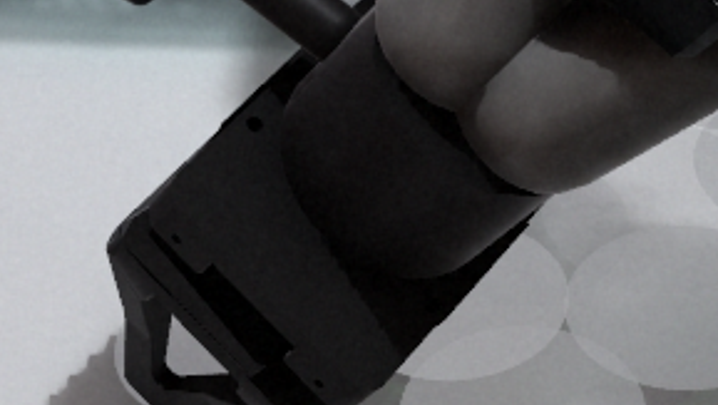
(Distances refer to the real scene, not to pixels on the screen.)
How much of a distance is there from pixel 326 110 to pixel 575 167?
5.8cm

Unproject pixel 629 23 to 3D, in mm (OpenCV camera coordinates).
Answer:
(55, -36, 498)

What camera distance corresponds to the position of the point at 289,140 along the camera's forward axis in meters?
0.544

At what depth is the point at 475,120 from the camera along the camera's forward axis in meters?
0.508

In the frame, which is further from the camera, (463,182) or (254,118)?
(254,118)

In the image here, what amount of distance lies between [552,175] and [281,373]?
89 millimetres

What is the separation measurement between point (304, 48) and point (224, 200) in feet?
0.129

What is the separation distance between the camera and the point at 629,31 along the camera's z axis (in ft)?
1.632

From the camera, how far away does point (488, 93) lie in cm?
50.5

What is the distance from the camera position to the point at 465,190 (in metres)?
0.512

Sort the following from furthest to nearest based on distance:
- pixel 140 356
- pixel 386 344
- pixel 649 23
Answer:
1. pixel 140 356
2. pixel 386 344
3. pixel 649 23

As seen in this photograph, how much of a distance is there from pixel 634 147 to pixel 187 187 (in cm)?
9.8

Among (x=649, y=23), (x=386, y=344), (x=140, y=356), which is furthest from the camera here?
(x=140, y=356)

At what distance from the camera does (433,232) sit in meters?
0.528

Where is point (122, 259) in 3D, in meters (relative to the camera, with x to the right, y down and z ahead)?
(-0.054, 0.013, 0.552)

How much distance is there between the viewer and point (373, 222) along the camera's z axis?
530 millimetres

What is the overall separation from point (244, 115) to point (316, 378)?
0.062 m

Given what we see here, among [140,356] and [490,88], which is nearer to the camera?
[490,88]

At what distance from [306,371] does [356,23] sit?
0.078 metres

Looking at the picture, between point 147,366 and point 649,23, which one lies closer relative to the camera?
point 649,23

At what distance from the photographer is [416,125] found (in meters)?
0.510

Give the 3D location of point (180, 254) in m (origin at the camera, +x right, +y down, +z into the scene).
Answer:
(-0.040, 0.012, 0.538)

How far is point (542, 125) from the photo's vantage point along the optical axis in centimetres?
50.0
